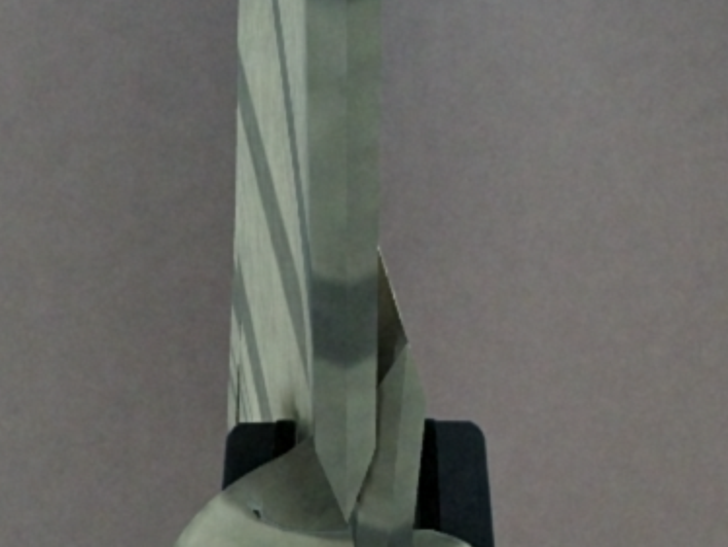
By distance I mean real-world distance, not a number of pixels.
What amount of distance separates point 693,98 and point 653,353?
83 millimetres

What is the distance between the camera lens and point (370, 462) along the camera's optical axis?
0.102 metres

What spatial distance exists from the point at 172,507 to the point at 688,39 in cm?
22.3

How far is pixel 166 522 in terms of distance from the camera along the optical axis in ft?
1.545

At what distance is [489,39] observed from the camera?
0.486m

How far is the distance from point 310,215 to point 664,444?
1.309 feet

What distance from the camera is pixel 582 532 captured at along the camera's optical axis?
0.469 meters

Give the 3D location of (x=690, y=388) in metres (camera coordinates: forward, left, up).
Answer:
(0.473, -0.103, -0.036)

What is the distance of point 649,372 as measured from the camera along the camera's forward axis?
474 millimetres

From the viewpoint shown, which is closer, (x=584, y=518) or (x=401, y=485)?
(x=401, y=485)

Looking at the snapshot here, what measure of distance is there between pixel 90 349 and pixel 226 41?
108 mm

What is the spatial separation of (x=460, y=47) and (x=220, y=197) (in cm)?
9.1

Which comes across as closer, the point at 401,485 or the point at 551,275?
the point at 401,485

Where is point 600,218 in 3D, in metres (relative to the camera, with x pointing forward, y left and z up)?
(0.479, -0.076, 0.017)

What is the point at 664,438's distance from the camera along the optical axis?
0.472 m

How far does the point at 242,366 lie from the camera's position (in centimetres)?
18.0

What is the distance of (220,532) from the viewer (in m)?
0.117

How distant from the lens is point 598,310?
0.476m

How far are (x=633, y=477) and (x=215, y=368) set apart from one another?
0.137 m

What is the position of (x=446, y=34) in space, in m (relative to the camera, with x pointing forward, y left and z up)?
(0.486, -0.027, 0.077)
